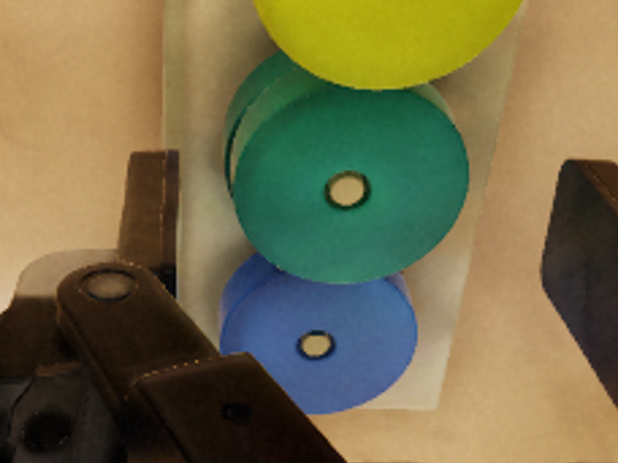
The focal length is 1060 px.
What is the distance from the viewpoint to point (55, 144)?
0.20 metres

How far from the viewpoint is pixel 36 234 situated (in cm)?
20.6

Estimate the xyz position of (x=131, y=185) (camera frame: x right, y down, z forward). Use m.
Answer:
(-0.024, -0.006, 0.141)

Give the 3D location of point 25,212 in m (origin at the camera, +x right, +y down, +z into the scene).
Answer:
(-0.055, -0.004, 0.202)

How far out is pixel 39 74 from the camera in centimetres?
18.7

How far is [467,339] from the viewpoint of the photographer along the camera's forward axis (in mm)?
231

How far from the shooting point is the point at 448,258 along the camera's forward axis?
20.4 cm

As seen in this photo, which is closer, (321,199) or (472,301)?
(321,199)

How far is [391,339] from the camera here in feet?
0.66

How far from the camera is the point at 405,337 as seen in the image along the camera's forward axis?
7.89 inches

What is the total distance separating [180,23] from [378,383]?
0.08 metres

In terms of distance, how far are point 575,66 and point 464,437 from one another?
0.307ft

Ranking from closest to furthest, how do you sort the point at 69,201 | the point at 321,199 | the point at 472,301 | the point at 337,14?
the point at 337,14, the point at 321,199, the point at 69,201, the point at 472,301

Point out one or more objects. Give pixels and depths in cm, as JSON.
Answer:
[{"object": "green disc", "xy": [280, 66], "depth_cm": 17.1}]

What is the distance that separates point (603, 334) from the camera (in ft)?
0.47

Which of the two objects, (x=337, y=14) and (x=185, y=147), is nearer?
(x=337, y=14)

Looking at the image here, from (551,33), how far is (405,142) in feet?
0.15
